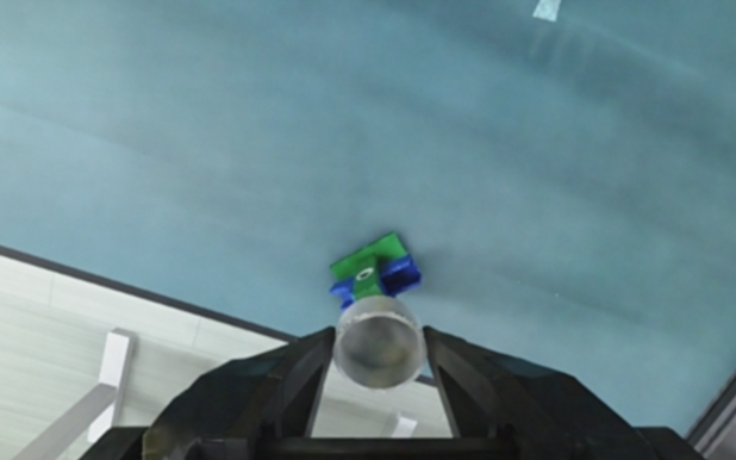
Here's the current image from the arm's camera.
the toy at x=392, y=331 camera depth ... 173 mm
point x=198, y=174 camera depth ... 226 mm
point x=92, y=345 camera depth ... 1075 mm
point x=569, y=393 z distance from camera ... 79 mm
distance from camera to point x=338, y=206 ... 234 mm
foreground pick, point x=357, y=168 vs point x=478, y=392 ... point x=478, y=392
